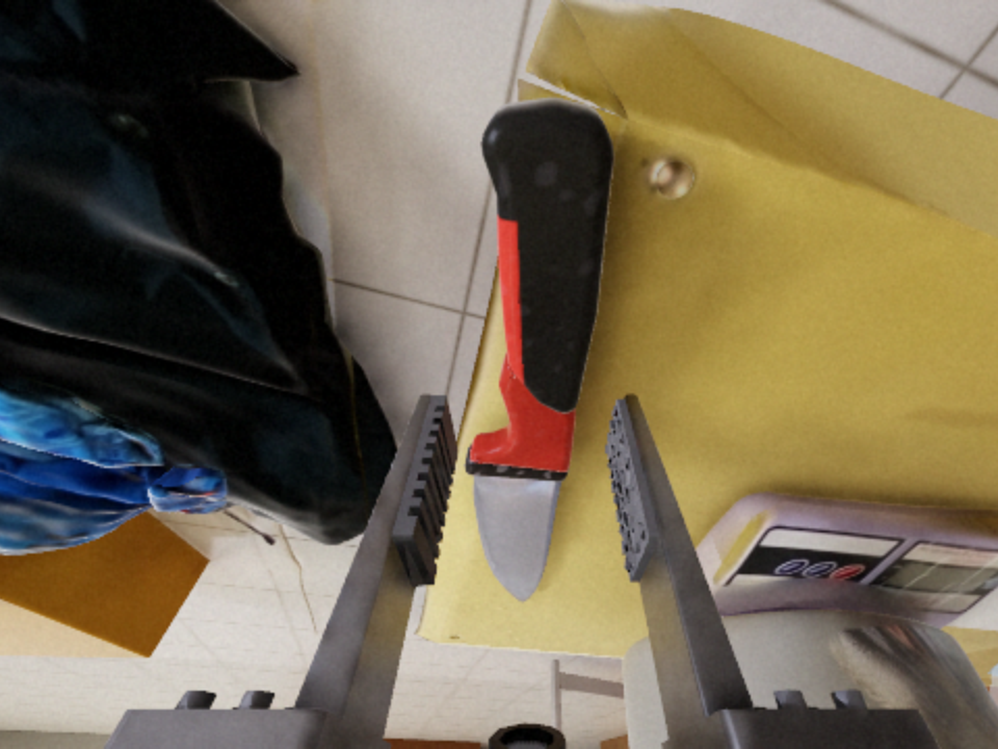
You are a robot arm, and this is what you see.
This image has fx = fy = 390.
Is the closest approach of the TCP's axis to the knife at (558, 296) within 1.7 cm?
a: No b: Yes
Answer: a
The gripper must shift which way to line up with the surface at (82, 402), left or right?
a: right b: left
Answer: b
Compared with the jaws, is the surface at (233, 408) on the left or the right?
a: right b: left
Answer: b
If the gripper were to line up with the surface at (13, 290), would it shift left or right?
a: left b: right
Answer: a
The surface at (233, 408): still ahead of the fingertips after they advance 7 cm in the direction they face?
a: No b: Yes
Answer: b
